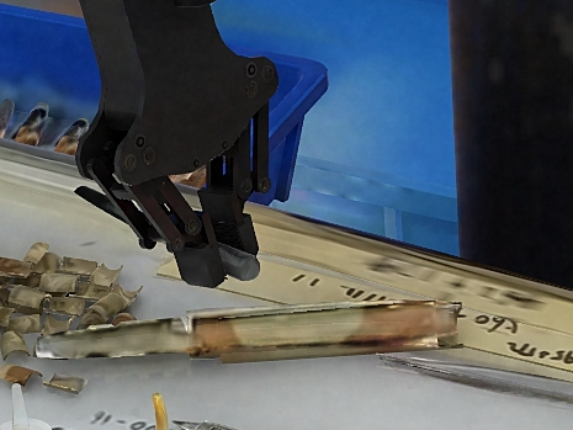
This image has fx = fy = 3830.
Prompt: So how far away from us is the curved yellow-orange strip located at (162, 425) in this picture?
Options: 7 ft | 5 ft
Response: 5 ft

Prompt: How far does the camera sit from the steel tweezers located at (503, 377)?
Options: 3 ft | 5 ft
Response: 5 ft

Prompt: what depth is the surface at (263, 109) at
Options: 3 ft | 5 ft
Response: 5 ft

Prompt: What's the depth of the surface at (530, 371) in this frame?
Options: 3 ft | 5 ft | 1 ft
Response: 5 ft

